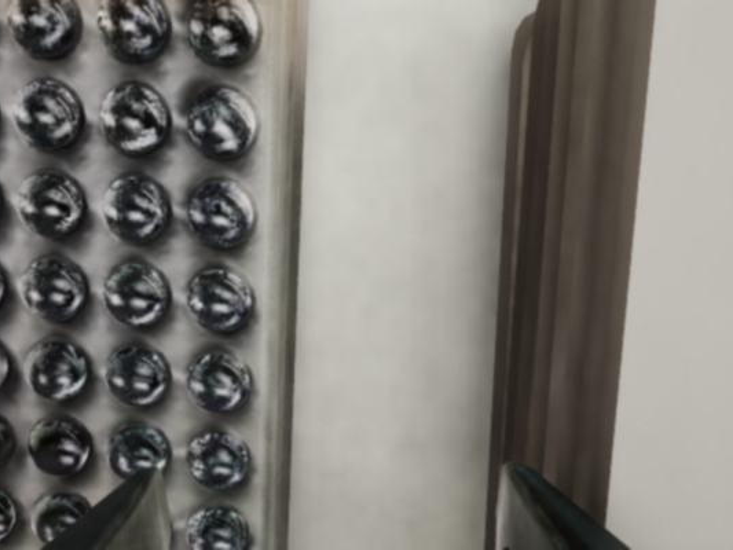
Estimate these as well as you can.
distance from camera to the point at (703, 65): 3.1in.
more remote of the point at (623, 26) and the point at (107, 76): The point at (107, 76).
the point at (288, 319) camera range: 5.9in.
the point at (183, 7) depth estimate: 5.2in.
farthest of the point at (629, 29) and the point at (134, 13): The point at (134, 13).
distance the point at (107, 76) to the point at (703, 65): 4.6in.
